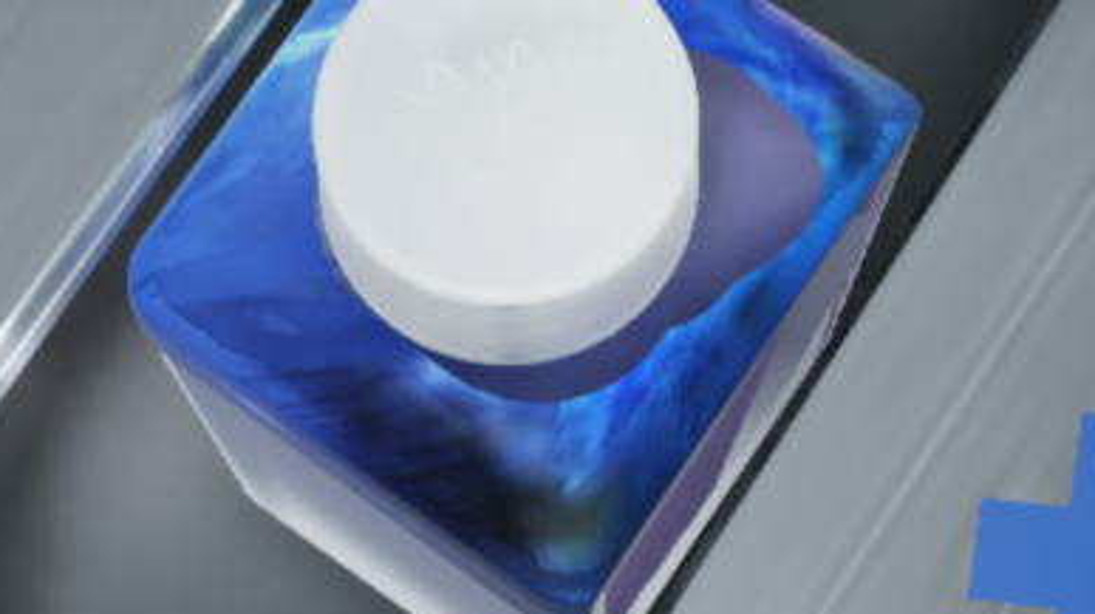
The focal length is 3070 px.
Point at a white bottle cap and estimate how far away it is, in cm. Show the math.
Position in the image: (431, 182)
Edge pixels: (319, 182), (698, 182)
Apparent size = 698 - 319 = 379 px
Physical size ≈ 3.7 cm
Distance from the camera = focal length * physical size / apparent size = 3070 * 3.7 / 379 = 30.0 cm
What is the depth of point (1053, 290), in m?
0.330
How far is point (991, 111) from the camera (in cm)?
33.4
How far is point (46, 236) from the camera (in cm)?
34.3
